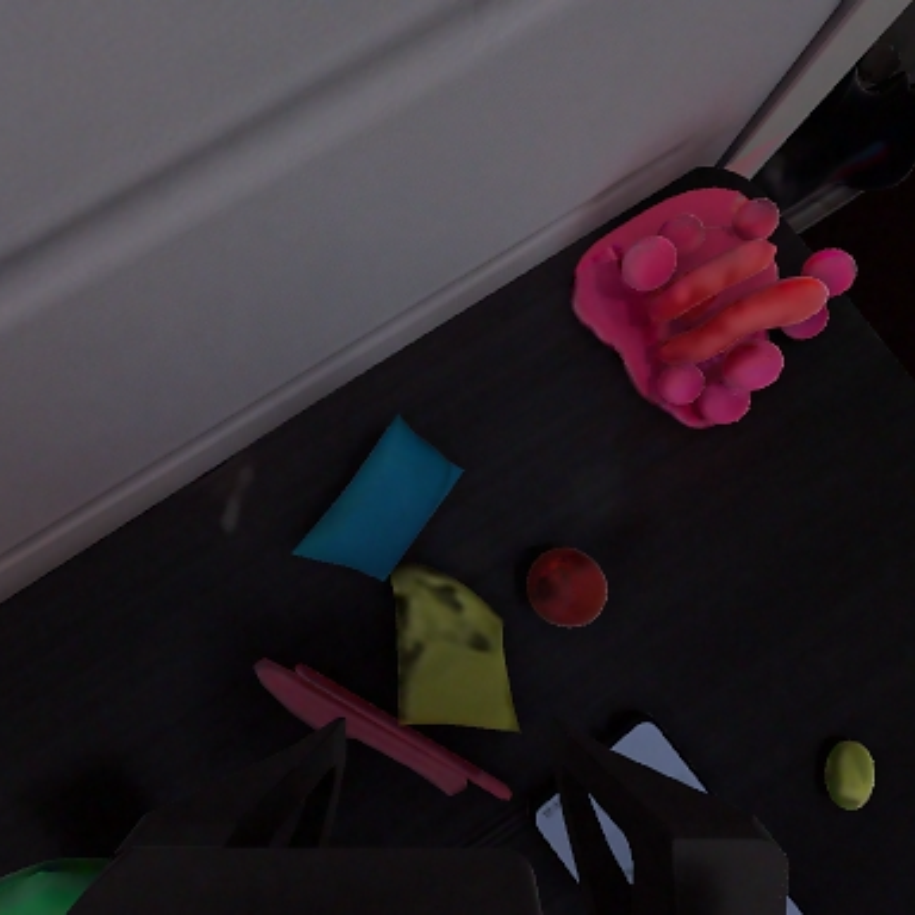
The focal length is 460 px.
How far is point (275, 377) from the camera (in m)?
0.17
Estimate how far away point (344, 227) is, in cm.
12.2
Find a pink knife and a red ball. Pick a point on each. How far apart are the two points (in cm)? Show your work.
Pink knife: pixel (299, 699), depth: about 20.1 cm
Red ball: pixel (573, 596), depth: about 18.2 cm
Difference in the image plane: about 12.6 cm
Depth difference = 20.1 - 18.2 = 1.9 cm
Distance = sqrt(difference in the image plane^2 + depth difference^2) = sqrt(12.6^2 + 1.9^2) = 12.7 cm
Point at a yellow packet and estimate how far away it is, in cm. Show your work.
Pixel: (456, 654)
Edges: (452, 576), (459, 723)
Size in pixels = sqrt((459 - 452)^2 + (723 - 576)^2) = 147 px
Actual size: about 5.9 cm
Distance from the camera = focal length * actual size / size in pixels = 460 * 5.9 / 147 = 18.5 cm
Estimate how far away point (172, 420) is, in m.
0.16
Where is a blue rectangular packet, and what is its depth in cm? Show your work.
Pixel: (384, 523)
Edges: (340, 564), (431, 445)
Size in pixels = sqrt((431 - 340)^2 + (564 - 445)^2) = 150 px
Actual size: about 5.9 cm
Distance from the camera = focal length * actual size / size in pixels = 460 * 5.9 / 150 = 18.1 cm
